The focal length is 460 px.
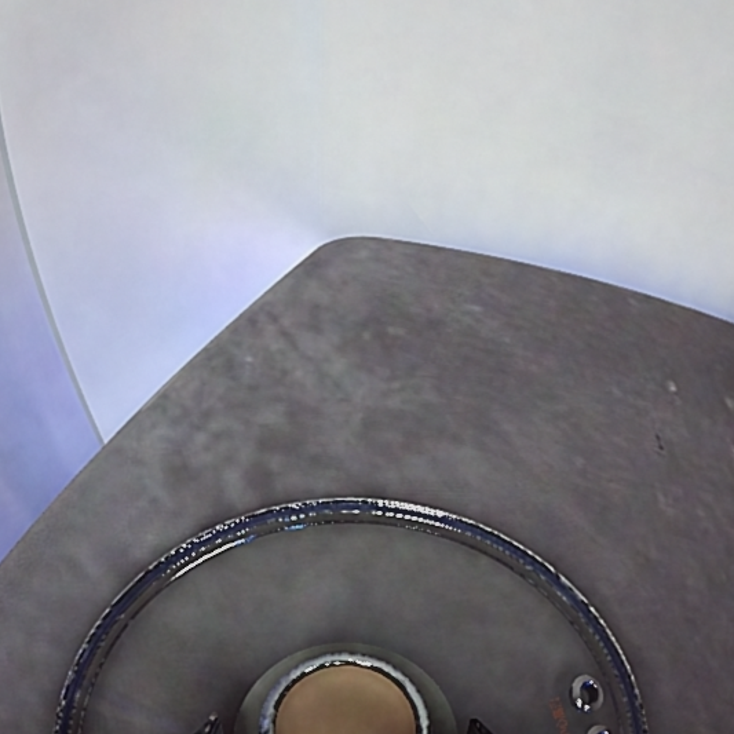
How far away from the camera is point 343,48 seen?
1.425ft

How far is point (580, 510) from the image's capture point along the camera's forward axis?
226mm

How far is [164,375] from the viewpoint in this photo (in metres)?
0.829

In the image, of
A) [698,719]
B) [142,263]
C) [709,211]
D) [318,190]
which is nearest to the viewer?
[698,719]

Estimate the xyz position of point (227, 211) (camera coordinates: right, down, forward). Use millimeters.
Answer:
(-187, -217, 595)

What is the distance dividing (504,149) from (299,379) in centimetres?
34.1

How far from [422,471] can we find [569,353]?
0.185m

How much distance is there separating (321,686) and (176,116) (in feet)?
2.136

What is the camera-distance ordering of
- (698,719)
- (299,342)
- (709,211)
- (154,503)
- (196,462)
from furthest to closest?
(709,211), (299,342), (196,462), (154,503), (698,719)

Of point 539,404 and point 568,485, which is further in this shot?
point 539,404

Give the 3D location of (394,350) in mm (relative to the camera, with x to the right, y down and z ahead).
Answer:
(20, -12, 345)

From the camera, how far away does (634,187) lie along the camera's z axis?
1.382ft

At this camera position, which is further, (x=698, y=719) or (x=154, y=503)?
(x=154, y=503)

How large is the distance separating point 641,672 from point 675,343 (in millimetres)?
335

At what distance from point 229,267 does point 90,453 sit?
0.754 metres

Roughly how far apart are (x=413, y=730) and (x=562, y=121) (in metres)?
0.512

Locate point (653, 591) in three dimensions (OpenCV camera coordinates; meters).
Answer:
(0.145, 0.107, 0.182)

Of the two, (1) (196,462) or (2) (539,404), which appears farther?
(2) (539,404)

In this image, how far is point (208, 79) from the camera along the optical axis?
0.490m

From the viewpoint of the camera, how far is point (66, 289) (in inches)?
30.94

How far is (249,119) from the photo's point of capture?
511 mm

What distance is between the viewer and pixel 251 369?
320 millimetres

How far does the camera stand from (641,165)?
0.406 metres
